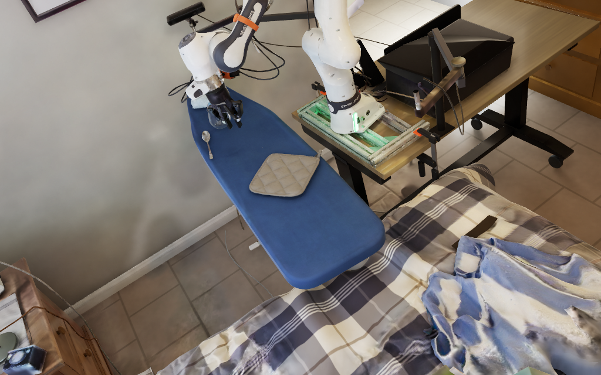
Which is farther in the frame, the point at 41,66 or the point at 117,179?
the point at 117,179

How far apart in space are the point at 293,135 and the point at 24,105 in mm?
1122

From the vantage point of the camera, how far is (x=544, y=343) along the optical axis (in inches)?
47.35

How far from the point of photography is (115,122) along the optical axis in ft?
7.545

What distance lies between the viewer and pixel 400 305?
148.1cm

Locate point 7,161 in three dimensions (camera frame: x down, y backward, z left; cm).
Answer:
(-11.1, -213.3, 125.0)

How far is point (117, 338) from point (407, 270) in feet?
5.559

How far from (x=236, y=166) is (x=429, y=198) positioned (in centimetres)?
70.7

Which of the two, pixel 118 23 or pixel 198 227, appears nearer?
pixel 118 23

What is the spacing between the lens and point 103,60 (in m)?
2.132

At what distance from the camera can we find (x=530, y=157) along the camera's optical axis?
273.0 centimetres

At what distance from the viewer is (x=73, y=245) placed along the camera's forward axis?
2.502 m

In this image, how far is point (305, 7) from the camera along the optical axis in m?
2.520

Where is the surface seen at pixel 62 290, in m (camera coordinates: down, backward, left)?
(0.539, -2.604, 1.239)

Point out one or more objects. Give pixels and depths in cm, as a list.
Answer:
- alarm clock [20,358]: 168.2 cm
- dark brown strip [487,222]: 160.7 cm
- quilted pot holder [297,168]: 176.3 cm

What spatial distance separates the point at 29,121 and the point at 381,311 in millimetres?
1637

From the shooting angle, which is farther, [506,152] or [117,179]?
[506,152]

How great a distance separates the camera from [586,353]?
1.169 metres
